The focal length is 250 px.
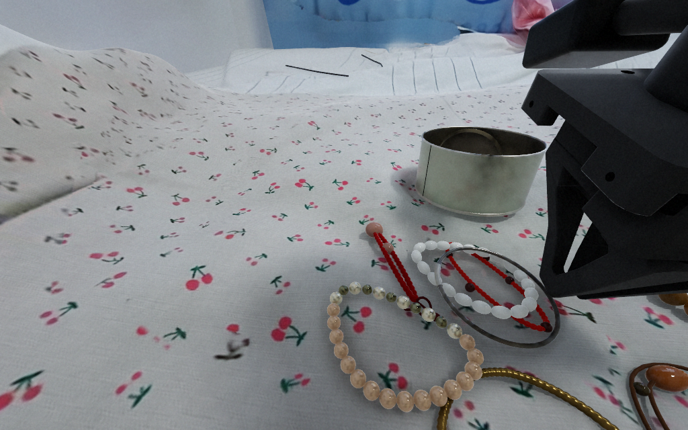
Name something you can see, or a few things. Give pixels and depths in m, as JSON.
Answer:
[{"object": "white oval bead bracelet", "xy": [504, 312], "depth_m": 0.130}, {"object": "brown cord jewelry", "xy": [662, 375], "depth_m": 0.107}, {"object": "red string bracelet", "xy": [471, 287], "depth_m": 0.150}, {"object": "metal tin", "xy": [463, 164], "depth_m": 0.194}, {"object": "silver bangle", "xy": [441, 288], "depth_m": 0.141}, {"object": "thin gold bracelet", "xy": [536, 381], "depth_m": 0.105}]

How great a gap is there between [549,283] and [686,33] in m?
0.11

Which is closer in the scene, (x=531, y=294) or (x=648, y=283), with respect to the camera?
(x=648, y=283)

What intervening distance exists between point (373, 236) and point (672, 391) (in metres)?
0.15

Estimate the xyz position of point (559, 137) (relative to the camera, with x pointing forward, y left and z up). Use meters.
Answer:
(0.109, -0.094, 0.034)

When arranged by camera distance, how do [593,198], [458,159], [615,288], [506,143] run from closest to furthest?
[593,198] → [615,288] → [458,159] → [506,143]

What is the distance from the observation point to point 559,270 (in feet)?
0.43

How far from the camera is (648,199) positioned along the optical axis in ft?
0.19

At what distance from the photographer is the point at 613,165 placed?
0.205 ft

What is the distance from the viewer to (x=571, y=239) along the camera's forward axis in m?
0.12

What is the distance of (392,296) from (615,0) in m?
0.17

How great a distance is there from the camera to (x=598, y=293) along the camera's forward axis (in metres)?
0.12

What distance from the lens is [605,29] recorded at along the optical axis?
0.365 feet

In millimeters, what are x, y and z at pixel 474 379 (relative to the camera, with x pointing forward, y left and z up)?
(104, -54, -68)

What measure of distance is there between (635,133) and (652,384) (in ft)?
0.39

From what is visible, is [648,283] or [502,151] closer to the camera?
[648,283]

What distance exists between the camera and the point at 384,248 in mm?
167

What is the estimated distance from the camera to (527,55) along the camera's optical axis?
14.6 cm
